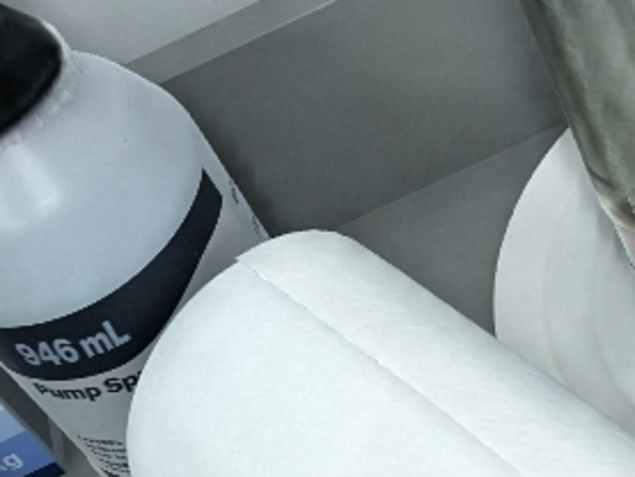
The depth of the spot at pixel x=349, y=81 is 0.591 m.
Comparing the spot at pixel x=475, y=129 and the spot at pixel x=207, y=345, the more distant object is the spot at pixel x=475, y=129.
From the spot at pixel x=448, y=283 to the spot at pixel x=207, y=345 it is 0.143 m.
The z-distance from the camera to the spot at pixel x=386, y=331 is 0.454 m.
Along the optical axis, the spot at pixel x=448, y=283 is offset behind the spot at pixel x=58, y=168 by 0.123 m.
